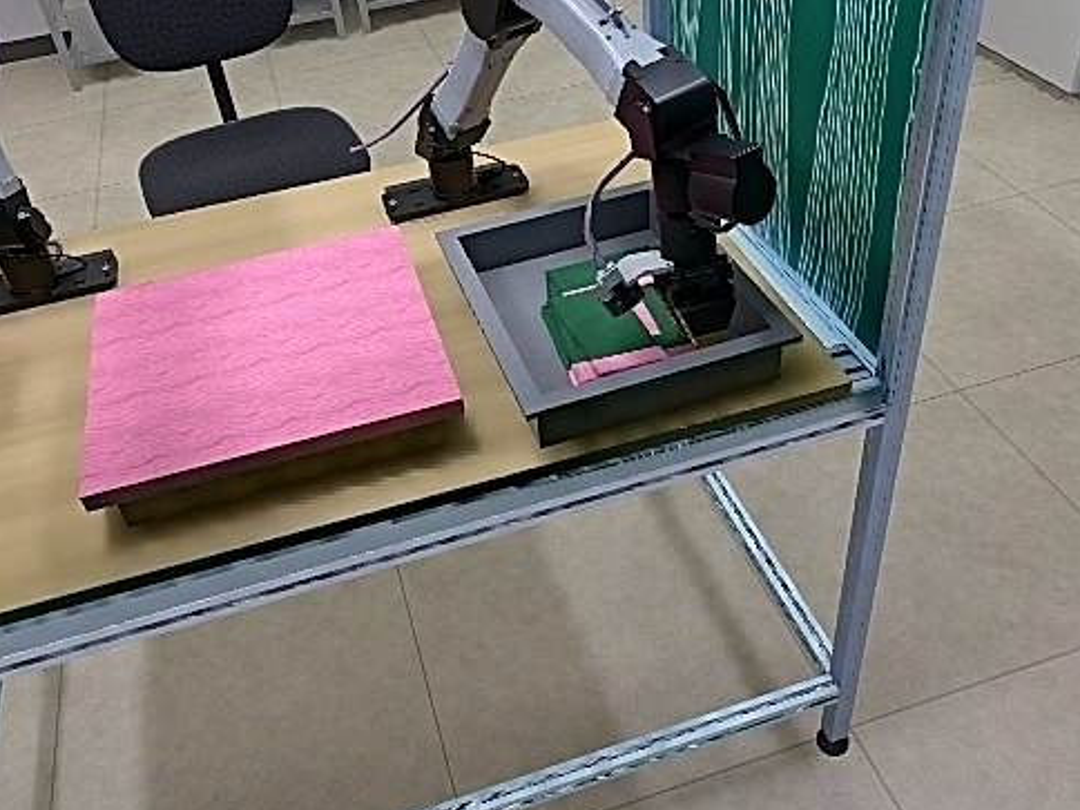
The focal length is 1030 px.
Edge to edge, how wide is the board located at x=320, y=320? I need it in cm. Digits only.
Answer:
36.0
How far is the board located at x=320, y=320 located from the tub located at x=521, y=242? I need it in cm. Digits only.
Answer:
28.5
